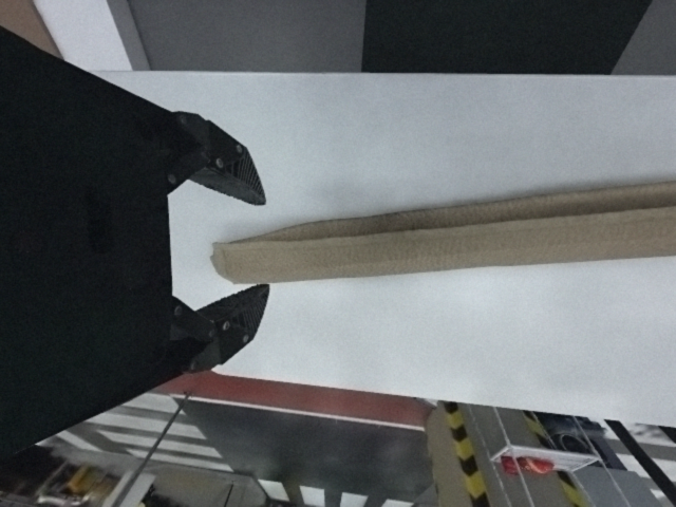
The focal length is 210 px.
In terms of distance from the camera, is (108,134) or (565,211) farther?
(565,211)

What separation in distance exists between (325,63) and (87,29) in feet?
2.760

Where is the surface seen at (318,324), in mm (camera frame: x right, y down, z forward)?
(-37, 136, 399)

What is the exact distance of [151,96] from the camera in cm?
22.7

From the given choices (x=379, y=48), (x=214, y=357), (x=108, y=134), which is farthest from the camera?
(x=379, y=48)

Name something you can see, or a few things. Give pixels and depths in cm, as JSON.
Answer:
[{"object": "long brown towel strip", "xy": [601, 231], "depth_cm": 22.6}]

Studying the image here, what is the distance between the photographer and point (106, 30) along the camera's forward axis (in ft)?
2.404

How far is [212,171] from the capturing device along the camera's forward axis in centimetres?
11.4

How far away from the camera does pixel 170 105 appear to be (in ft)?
0.753

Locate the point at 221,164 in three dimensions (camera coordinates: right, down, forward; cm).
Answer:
(-6.5, -5.0, 11.7)

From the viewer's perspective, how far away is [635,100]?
191mm

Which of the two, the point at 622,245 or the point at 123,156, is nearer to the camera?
the point at 123,156

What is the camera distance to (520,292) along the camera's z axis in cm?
31.4

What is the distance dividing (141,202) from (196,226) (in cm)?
29.0

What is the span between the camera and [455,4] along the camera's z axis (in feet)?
1.545

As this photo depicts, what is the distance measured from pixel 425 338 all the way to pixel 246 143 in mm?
419

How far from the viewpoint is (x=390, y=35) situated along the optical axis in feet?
1.662

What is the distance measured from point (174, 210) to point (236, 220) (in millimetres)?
89
